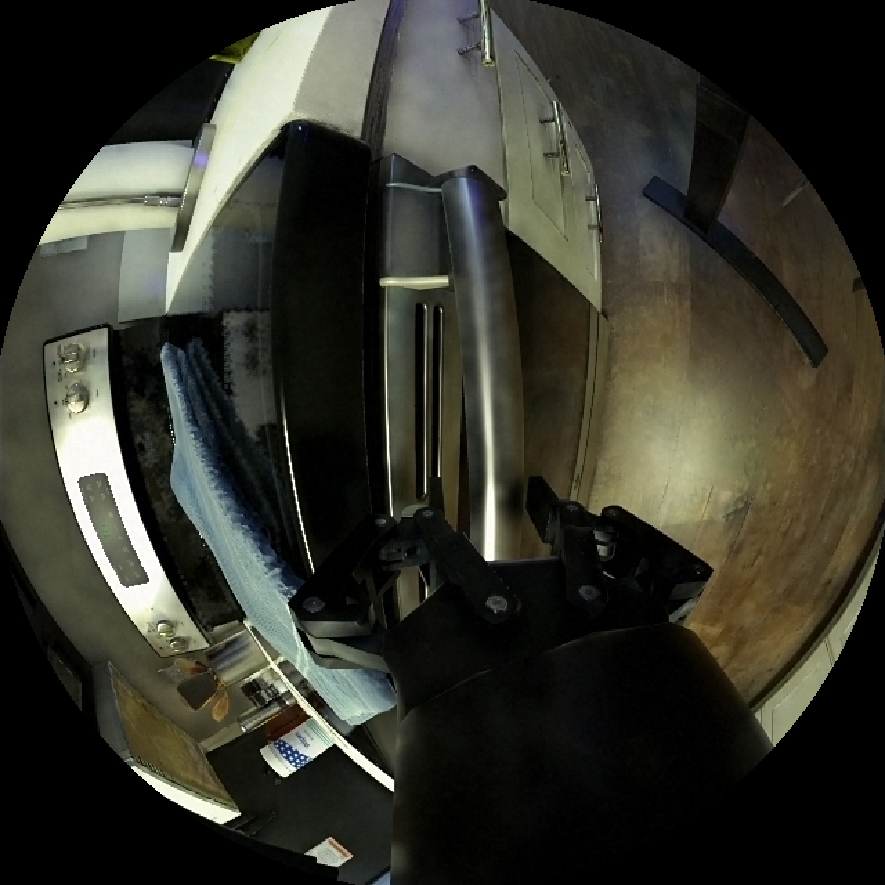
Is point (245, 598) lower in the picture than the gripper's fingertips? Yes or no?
yes
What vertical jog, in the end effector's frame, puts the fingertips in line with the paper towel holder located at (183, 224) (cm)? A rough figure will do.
up 24 cm
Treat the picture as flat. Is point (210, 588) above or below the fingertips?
below
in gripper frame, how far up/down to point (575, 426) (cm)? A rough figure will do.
down 5 cm
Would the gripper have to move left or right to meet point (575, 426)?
right
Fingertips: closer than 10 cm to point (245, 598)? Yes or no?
no
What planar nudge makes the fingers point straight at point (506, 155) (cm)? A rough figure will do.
right 4 cm, then up 28 cm
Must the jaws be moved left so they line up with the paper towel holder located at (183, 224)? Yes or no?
yes
